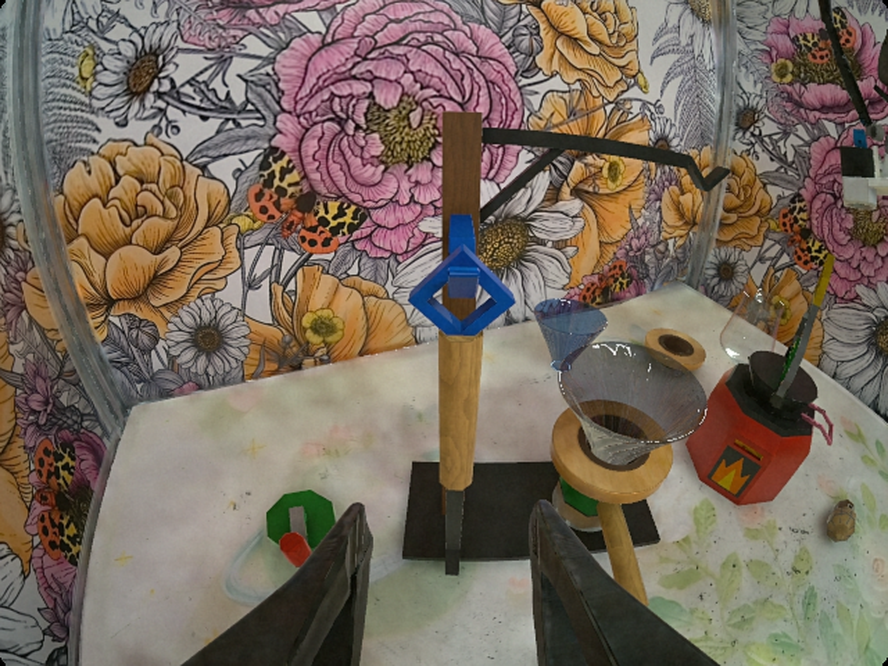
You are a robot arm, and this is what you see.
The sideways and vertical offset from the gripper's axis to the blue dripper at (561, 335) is 0.14 m right and 0.11 m down.
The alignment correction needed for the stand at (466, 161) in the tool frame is 0.01 m right and 0.09 m up.
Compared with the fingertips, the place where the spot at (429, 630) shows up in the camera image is lower.
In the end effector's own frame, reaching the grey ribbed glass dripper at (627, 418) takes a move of 0.15 m right, 0.09 m down and 0.15 m forward.
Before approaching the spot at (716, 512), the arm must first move 0.27 m right and 0.20 m down.
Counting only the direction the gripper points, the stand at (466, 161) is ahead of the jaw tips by 0.12 m.
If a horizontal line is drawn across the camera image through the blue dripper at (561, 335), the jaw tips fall below it.
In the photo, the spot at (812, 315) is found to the right of the gripper.
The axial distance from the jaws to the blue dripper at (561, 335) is 0.33 m.
